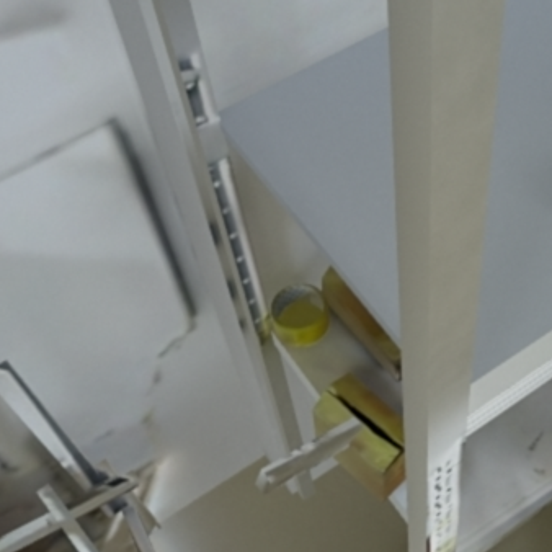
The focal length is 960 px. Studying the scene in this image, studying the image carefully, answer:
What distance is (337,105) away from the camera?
1.15 m

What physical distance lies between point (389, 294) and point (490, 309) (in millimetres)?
106

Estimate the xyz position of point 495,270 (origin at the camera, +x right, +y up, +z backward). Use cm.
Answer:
(23.2, 0.6, -98.8)

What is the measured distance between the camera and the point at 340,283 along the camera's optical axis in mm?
1490

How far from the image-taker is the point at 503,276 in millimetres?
982

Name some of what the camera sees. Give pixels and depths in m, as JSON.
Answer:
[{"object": "yellow tape roll", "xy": [294, 309], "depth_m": 1.563}]

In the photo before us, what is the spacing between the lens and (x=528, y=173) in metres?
1.05

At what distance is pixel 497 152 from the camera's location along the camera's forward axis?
1076 mm

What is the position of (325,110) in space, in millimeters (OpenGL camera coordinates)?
(61, 198, -1143)

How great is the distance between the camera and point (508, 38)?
46.29 inches

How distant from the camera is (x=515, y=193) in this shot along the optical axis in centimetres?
104.0

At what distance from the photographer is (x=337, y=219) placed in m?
1.05
